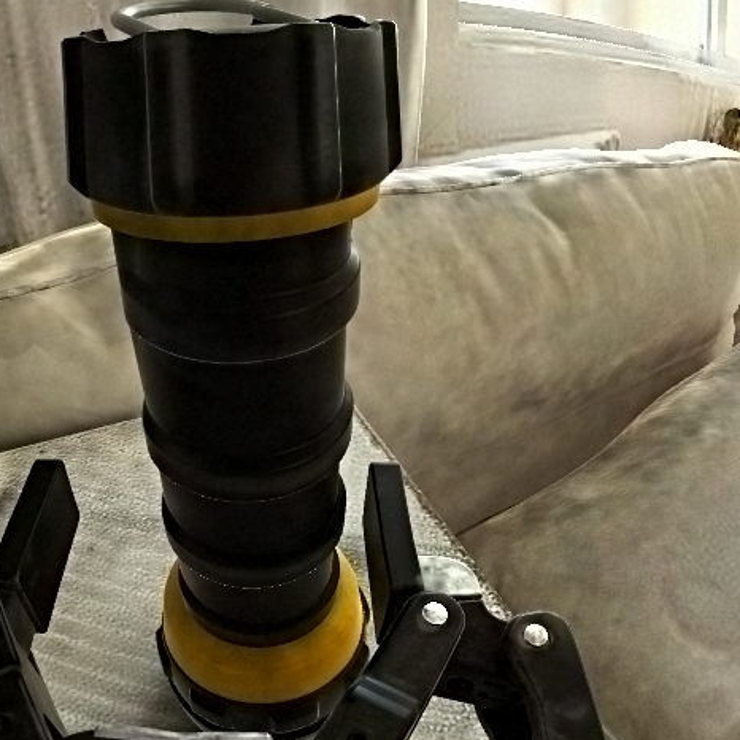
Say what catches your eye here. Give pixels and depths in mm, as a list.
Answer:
- black yellow torch (262, 329): 93 mm

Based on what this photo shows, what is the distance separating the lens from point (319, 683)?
15.4 centimetres

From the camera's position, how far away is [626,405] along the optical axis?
632 mm

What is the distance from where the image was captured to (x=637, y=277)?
0.512 meters

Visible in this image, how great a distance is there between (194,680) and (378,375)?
0.884 ft

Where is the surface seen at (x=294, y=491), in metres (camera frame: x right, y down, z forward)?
(-0.014, 0.023, 0.116)

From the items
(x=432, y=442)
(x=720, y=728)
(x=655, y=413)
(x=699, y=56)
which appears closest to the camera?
(x=720, y=728)

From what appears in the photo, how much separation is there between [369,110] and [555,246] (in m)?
0.419

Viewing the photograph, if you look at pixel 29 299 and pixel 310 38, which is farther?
pixel 29 299

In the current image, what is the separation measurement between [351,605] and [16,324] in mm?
242

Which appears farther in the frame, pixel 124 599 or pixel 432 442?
pixel 432 442

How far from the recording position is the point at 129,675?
19.1 centimetres

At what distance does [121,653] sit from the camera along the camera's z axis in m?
0.198

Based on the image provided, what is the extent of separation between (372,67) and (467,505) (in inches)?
19.61

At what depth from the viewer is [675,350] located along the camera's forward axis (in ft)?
2.048

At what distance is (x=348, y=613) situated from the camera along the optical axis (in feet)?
0.524

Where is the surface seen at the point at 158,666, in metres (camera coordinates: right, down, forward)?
(-0.075, 0.108, 0.196)

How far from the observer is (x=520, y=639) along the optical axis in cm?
10.1
